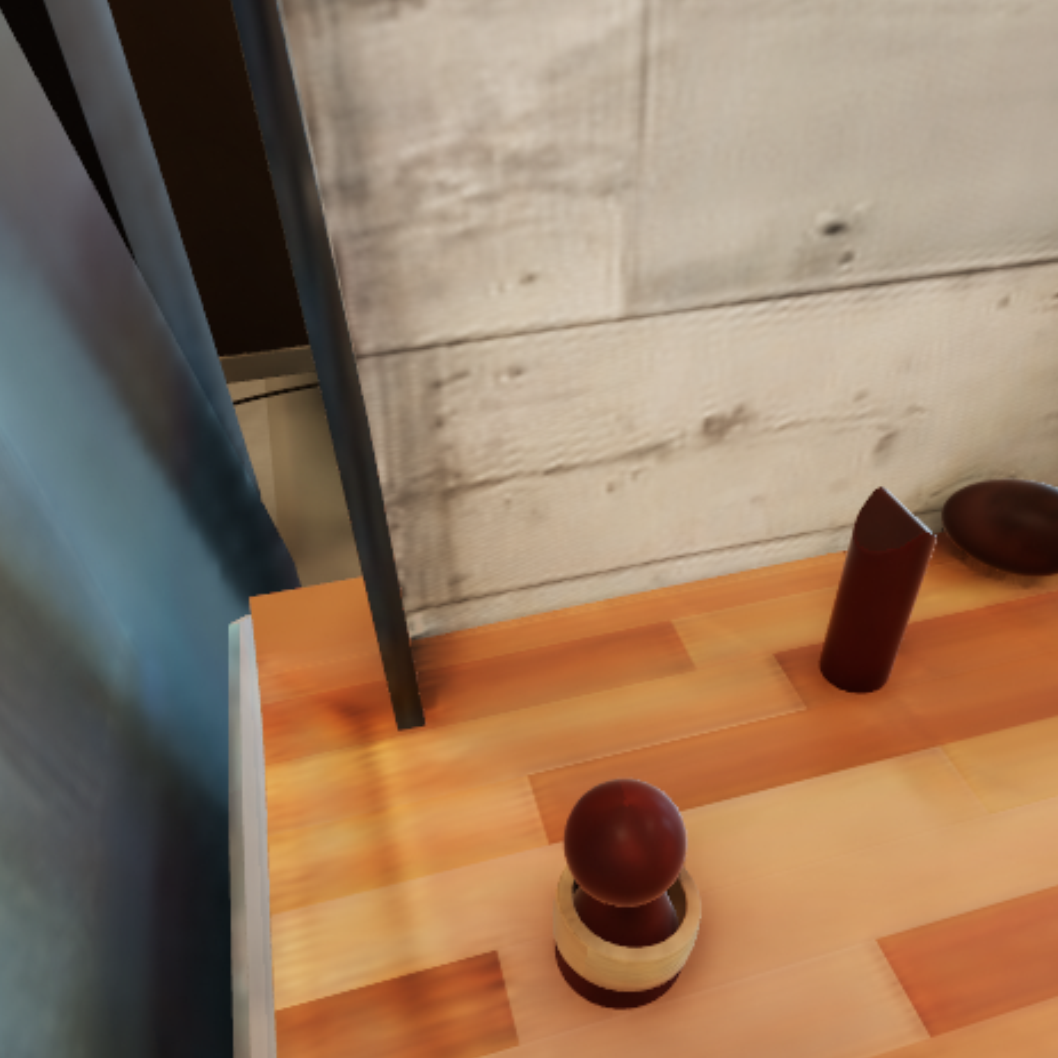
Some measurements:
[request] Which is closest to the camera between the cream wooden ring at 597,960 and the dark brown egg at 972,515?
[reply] the cream wooden ring
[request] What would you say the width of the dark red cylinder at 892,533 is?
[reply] 1.0 inches
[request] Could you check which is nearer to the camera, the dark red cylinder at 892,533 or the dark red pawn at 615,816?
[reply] the dark red pawn
